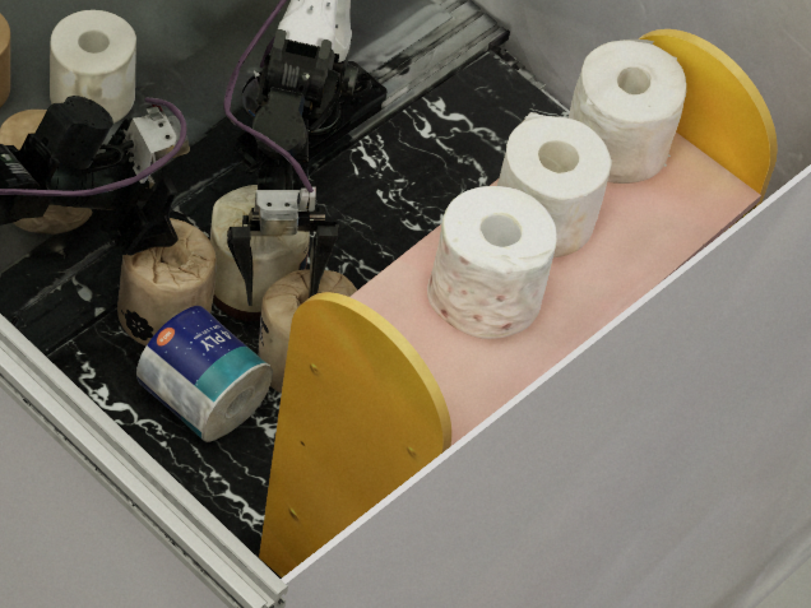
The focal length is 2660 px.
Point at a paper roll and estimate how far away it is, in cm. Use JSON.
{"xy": [198, 383], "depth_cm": 294.1}
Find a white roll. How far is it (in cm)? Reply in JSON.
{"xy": [481, 235], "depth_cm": 256.9}
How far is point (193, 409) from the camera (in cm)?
294.8
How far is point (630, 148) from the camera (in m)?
2.709
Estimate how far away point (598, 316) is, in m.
2.648
